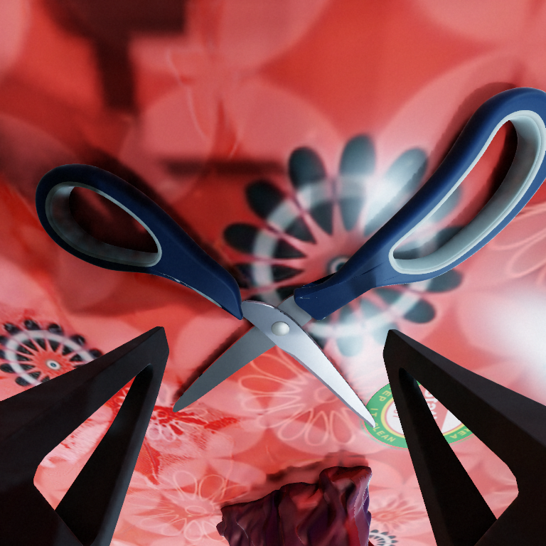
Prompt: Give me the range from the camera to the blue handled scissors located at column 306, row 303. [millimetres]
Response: Depth: 120 mm.

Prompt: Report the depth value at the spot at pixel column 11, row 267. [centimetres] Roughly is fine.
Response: It's 13 cm away.

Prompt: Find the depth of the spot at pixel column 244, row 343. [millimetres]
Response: Somewhere near 138 mm.

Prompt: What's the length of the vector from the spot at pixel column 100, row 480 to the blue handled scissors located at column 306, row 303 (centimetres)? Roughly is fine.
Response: Best guess: 9 cm.

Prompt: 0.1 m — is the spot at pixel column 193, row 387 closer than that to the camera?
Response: no

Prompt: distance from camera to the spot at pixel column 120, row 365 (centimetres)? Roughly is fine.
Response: Estimated at 8 cm.

